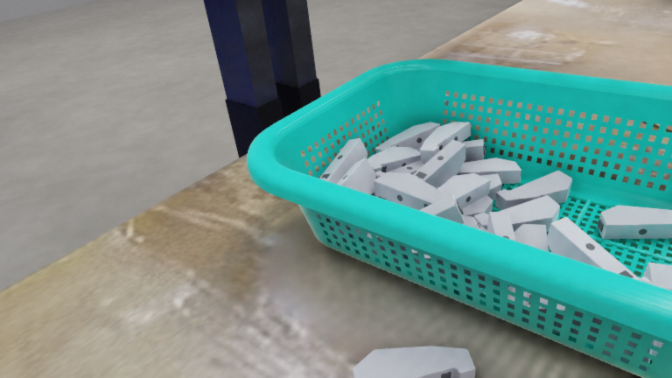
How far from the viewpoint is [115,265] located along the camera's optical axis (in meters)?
0.24

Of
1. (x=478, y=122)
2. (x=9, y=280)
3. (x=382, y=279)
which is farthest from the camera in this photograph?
(x=9, y=280)

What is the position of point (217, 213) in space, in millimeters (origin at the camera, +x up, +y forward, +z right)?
(-14, 271, -68)

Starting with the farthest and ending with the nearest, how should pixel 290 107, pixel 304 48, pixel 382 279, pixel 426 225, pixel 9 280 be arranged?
pixel 9 280 → pixel 290 107 → pixel 304 48 → pixel 382 279 → pixel 426 225

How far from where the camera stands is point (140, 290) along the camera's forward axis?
0.22m

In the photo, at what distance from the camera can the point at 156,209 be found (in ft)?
0.93

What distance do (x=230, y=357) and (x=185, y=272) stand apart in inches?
2.41

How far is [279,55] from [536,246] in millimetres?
662

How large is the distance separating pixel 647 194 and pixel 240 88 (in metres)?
0.62

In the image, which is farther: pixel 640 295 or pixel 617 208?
pixel 617 208

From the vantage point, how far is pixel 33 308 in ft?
0.72

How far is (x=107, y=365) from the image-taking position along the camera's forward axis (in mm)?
188

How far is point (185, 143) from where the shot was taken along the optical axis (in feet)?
6.76

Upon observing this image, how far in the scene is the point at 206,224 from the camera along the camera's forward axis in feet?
0.86

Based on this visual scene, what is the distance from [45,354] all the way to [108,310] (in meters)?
0.03

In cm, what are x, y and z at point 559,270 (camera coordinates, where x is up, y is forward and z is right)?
(-2.3, 13.1, 6.2)

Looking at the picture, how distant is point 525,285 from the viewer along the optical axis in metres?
0.14

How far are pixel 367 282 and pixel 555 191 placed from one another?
0.11m

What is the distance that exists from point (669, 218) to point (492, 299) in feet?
0.34

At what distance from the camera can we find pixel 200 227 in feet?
0.86

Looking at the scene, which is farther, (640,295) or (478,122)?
(478,122)

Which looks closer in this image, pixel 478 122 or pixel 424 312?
pixel 424 312

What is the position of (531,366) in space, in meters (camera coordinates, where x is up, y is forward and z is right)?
(-0.063, 0.169, 0.070)
